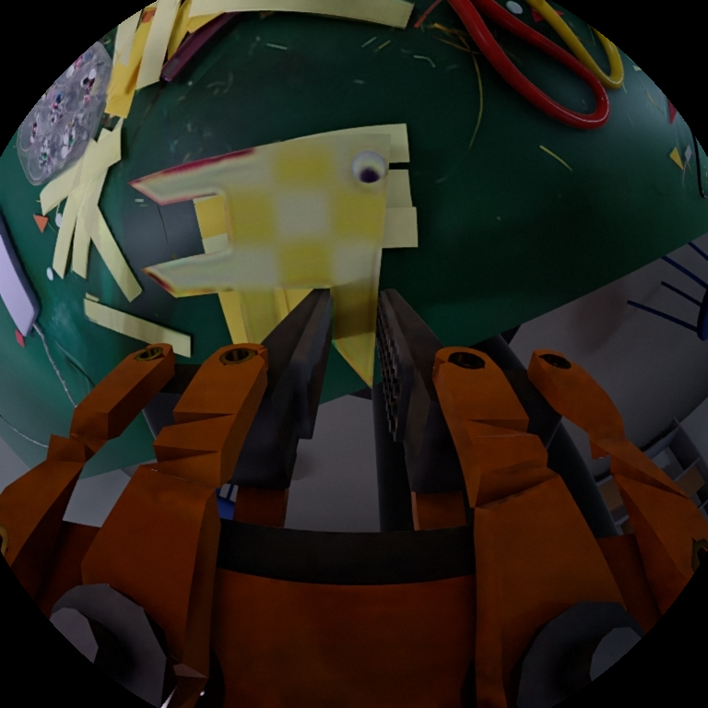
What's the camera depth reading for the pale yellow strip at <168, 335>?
Around 0.15 metres.
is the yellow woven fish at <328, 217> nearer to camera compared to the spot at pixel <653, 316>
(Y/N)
Y.
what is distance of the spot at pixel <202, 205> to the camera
Around 0.11 metres.
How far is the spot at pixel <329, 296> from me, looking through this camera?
Around 0.10 metres.
